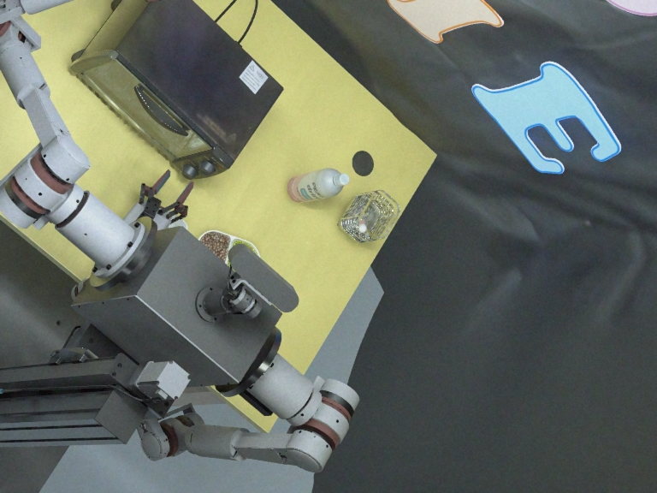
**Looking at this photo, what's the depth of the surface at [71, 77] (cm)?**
440 cm.

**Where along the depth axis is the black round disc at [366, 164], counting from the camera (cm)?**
Roughly 479 cm from the viewpoint.

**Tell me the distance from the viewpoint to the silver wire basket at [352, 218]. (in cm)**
Its depth is about 474 cm.

